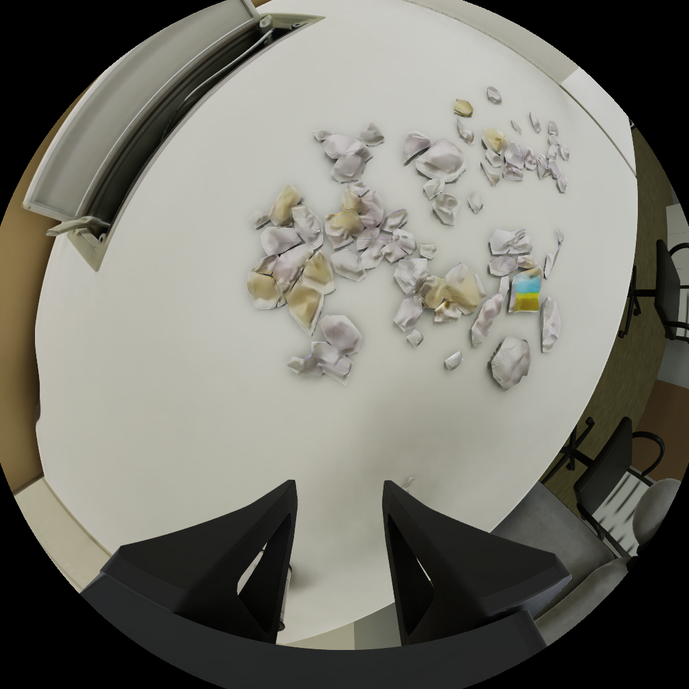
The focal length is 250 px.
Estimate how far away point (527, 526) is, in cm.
21.1
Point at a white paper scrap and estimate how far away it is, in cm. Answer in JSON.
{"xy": [414, 141], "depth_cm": 16.7}
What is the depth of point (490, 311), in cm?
19.0
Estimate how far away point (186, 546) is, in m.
0.03
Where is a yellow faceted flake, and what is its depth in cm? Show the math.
Position in the image: (264, 295)
Opposite edges: (258, 308), (266, 275)
Apparent size = √((266 − 258)² + (308 − 275)²) = 34 px
Actual size ≈ 2.7 cm
Depth = focal length × actual size ÷ apparent size = 250 × 2.7 ÷ 34 = 19.9 cm
